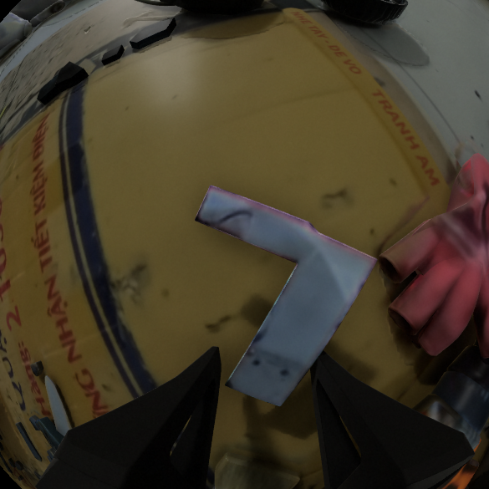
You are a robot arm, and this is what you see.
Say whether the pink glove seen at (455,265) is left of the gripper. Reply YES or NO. NO
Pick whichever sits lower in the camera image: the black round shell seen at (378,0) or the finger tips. The finger tips
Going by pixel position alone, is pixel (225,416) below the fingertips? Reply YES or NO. YES
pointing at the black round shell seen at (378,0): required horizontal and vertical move 0.126 m right, 0.297 m up
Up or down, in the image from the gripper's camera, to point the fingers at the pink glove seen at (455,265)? Up
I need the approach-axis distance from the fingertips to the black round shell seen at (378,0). 0.142 m
